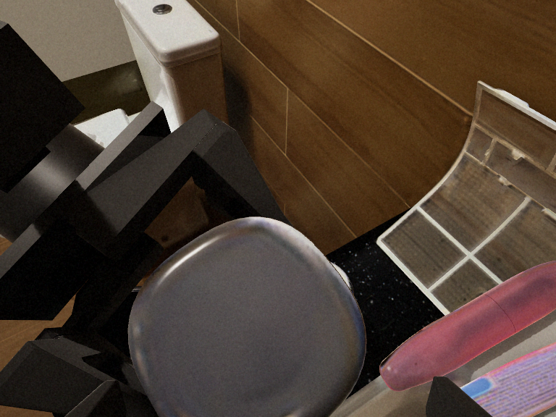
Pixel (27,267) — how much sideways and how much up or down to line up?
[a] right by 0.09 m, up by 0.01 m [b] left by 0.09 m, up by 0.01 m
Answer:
[b] left by 0.09 m, up by 0.01 m
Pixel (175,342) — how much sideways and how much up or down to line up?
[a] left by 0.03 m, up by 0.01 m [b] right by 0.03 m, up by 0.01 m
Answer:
[a] left by 0.03 m, up by 0.01 m
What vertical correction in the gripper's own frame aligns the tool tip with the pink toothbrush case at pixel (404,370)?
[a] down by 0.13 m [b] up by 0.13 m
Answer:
[a] down by 0.13 m
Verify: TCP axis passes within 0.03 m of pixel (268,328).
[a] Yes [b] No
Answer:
[a] Yes
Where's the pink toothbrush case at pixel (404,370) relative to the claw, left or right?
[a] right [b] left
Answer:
[a] right
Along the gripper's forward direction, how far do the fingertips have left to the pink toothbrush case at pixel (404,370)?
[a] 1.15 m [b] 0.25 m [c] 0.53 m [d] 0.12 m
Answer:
[d] 0.12 m
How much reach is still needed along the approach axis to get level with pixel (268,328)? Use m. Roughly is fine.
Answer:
0.01 m
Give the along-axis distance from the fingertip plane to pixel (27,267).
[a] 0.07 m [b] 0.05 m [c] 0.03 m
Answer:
[b] 0.05 m
